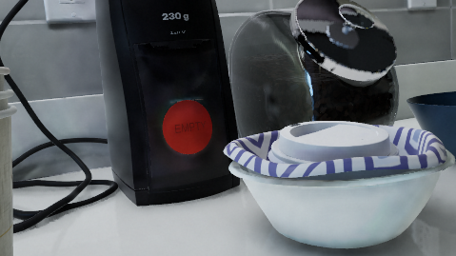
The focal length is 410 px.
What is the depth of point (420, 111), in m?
0.458
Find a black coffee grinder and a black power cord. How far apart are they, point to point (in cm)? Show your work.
Black coffee grinder: at (162, 88), depth ≈ 38.0 cm
Black power cord: at (29, 215), depth ≈ 37.8 cm
Offset in the image plane ≈ 16.8 cm
Depth offset = 38.0 - 37.8 = 0.2 cm
Distance = √(offset in the image plane² + depth offset²) = √(16.8² + 0.2²) = 16.8 cm
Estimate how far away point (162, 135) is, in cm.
37.9
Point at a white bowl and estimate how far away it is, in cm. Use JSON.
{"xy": [369, 208], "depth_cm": 24.5}
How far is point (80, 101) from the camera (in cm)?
55.5
